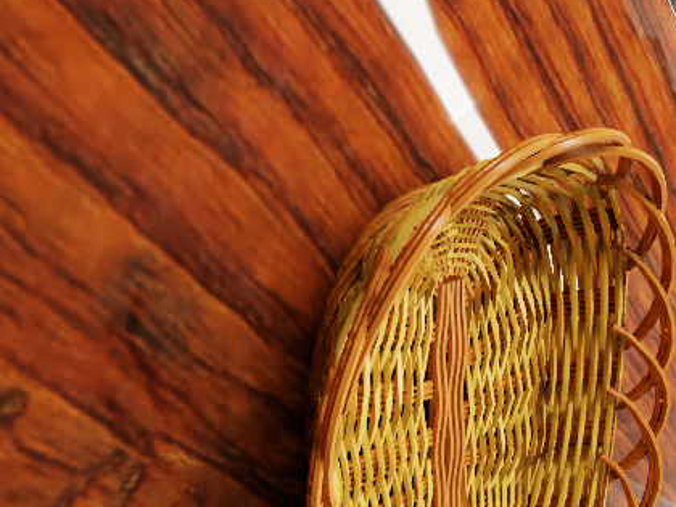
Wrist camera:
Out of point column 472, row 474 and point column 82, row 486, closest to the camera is point column 82, row 486.
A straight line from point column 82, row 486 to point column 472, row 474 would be 138 mm long.
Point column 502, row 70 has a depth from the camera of 229 mm.
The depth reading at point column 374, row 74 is 201 mm.
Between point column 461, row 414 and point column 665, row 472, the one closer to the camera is point column 461, row 414.
